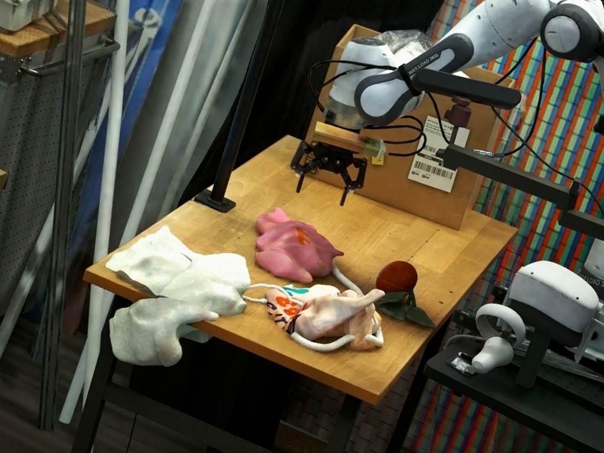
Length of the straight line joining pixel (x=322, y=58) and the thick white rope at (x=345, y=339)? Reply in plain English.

They're about 1.37 metres apart.

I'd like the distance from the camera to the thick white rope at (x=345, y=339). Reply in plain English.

It's roughly 3.78 metres from the lens.

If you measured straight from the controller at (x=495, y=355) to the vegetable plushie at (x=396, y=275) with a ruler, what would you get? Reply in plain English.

~0.40 metres

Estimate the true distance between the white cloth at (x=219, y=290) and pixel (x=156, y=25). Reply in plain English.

Looks like 1.69 metres.

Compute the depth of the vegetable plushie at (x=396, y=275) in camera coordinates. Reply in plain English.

Looks like 4.08 metres.

